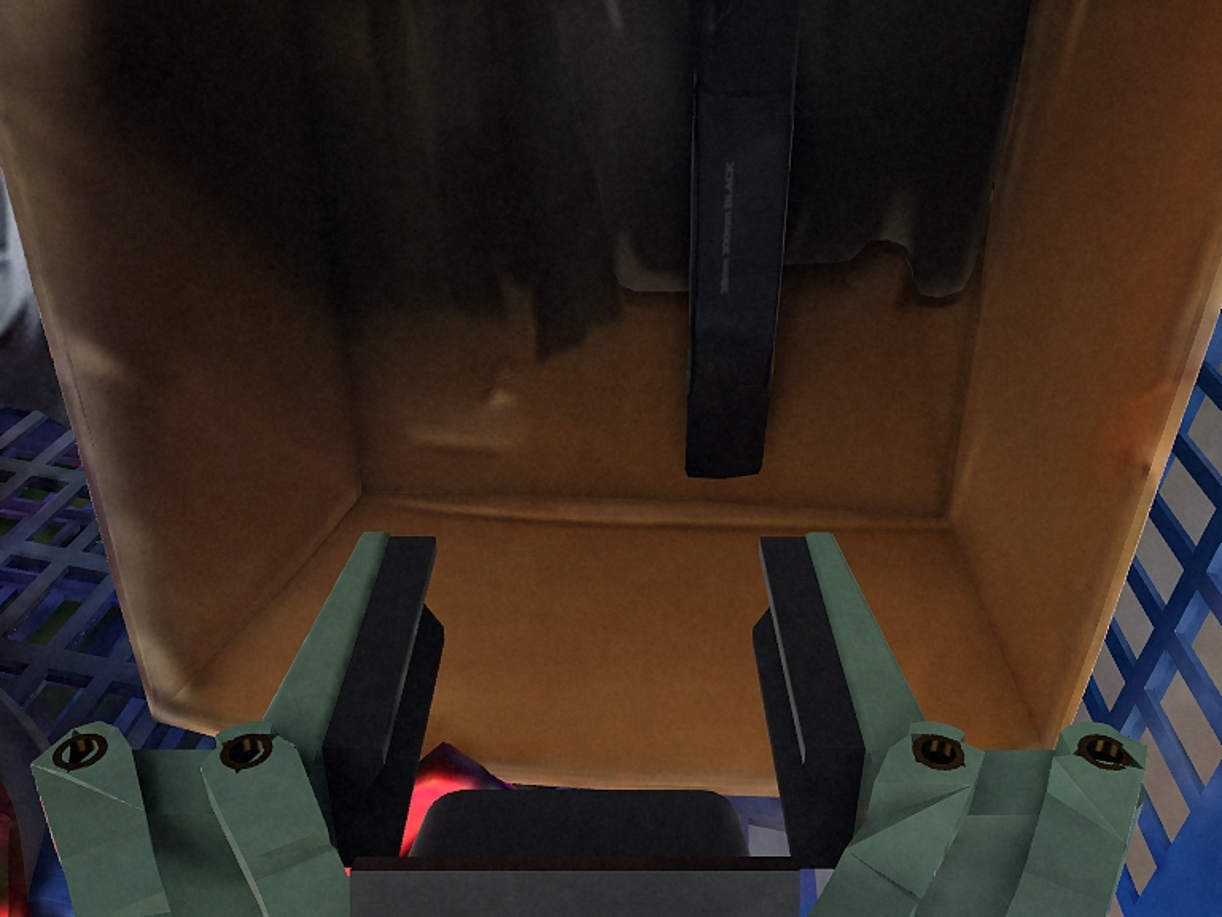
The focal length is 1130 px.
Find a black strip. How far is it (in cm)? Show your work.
Pixel: (758, 182)
Edge pixels: (690, 236), (784, 241)
Apparent size = √((784 - 690)² + (241 - 236)²) = 94 px
True size ≈ 3.9 cm
Distance from the camera = focal length × true size / apparent size = 1130 × 3.9 / 94 = 46.9 cm
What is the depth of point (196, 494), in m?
0.420
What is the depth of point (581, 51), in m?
0.447
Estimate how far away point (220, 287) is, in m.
0.427
